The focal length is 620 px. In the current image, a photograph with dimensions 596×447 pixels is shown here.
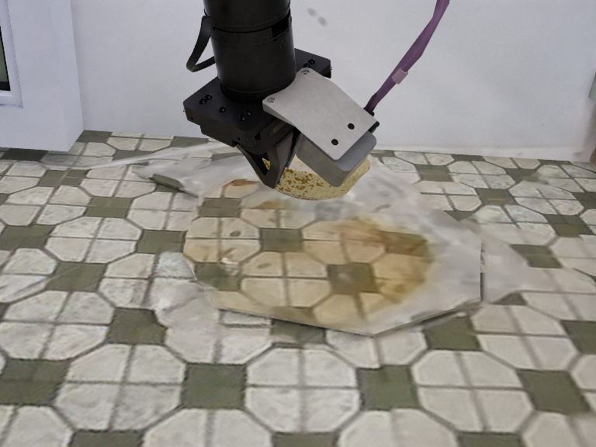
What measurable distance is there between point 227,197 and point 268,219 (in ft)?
0.20

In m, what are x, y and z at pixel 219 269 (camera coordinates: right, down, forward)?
(-0.069, 0.040, 0.538)

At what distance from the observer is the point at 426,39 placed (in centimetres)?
39.4

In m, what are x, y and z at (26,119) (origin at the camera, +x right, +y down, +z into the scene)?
(-0.292, -0.112, 0.663)

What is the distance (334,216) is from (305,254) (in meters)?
0.08

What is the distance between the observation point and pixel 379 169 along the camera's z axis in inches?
29.54

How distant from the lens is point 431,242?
2.000 ft

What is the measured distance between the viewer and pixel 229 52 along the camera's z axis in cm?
40.9

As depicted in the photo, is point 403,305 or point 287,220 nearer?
point 403,305

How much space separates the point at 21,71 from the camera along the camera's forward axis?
63.7 centimetres

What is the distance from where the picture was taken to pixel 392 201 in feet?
2.23

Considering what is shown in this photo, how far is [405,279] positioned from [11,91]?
1.498ft

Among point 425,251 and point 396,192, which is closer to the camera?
point 425,251

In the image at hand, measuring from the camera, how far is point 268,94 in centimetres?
43.1

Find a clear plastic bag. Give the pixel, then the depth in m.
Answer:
(247, 227), 0.602 m

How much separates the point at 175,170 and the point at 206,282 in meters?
0.22

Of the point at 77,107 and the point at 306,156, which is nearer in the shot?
the point at 306,156

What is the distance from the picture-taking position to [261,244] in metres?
0.58
